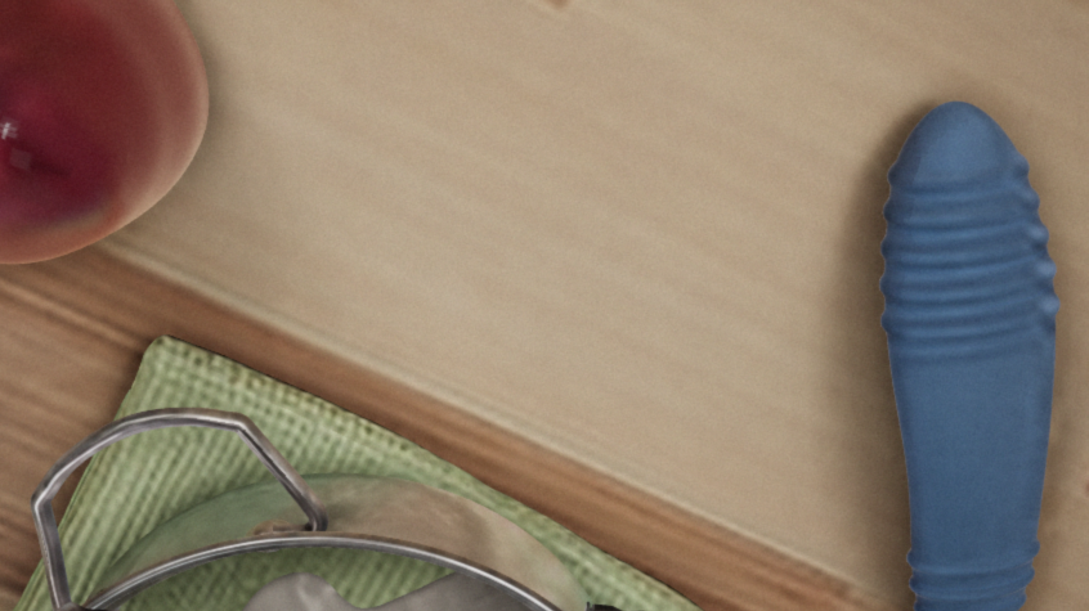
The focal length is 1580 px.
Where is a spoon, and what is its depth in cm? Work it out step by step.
Pixel: (995, 444)
Edge pixels: (898, 421), (1050, 421)
Size in the image = 1050 − 898 = 152 px
Real size ≈ 2.1 cm
Depth = focal length × real size / size in the image = 1580 × 2.1 / 152 = 21.8 cm
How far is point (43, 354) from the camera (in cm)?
23.5
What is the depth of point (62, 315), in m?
0.233
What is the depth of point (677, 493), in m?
0.246
